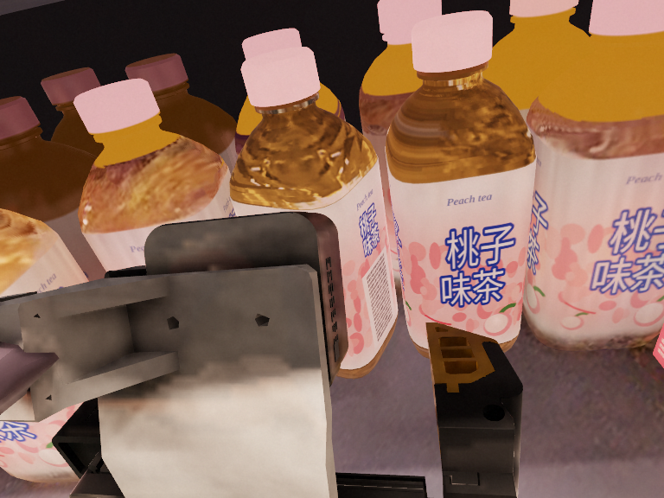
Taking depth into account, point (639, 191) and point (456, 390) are 16.2 centimeters apart.
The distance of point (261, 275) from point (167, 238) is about 2.8 centimeters.
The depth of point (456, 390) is 12.6 centimeters.
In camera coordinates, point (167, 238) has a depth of 9.4 centimeters.
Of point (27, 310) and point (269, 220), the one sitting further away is point (269, 220).
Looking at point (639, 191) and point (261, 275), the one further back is point (639, 191).
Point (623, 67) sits 20.1 centimeters from the camera.
